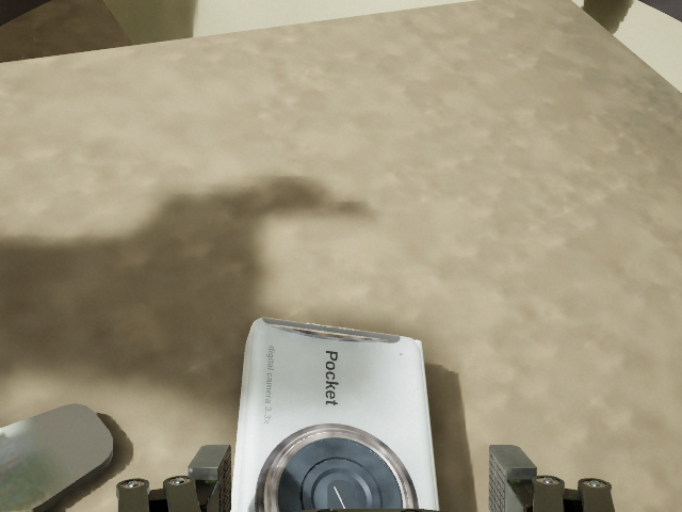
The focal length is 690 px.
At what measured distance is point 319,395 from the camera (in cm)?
22.8

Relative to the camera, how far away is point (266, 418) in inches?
8.58

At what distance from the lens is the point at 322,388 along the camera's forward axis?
0.754ft

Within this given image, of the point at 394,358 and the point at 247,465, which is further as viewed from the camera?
the point at 394,358

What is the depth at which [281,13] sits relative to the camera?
1016 millimetres

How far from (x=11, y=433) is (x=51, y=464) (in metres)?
0.02

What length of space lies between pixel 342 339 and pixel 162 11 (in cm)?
128.6

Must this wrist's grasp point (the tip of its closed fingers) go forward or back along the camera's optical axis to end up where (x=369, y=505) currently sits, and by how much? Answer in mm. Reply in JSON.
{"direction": "forward", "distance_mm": 24}

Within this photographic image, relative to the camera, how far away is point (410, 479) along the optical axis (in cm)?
21.6

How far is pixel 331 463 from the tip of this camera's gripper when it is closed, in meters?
0.03

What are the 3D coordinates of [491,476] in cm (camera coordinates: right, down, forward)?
(4.0, 5.8, 18.1)

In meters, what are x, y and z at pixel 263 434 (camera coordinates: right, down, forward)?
(-0.024, 0.056, 0.214)

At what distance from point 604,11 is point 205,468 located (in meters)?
0.57

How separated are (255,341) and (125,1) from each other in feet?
4.85

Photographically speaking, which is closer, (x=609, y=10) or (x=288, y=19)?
(x=609, y=10)

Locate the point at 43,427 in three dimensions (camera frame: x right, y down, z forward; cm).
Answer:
(-9.6, 5.5, 22.1)

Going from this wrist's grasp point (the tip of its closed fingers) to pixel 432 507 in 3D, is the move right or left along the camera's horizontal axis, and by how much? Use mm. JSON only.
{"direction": "right", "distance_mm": 23}

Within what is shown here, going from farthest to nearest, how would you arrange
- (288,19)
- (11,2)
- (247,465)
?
(288,19) > (247,465) > (11,2)

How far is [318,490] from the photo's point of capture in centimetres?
20.5

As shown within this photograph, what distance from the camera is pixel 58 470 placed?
0.21 metres

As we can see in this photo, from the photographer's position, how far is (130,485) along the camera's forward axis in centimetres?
15.5

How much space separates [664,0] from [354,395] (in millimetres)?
222

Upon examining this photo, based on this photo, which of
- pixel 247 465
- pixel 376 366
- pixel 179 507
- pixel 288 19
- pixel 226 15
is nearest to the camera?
pixel 179 507

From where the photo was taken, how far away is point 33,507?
20.5 cm

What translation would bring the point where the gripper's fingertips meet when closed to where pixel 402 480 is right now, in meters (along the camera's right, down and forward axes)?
(0.014, 0.010, 0.031)
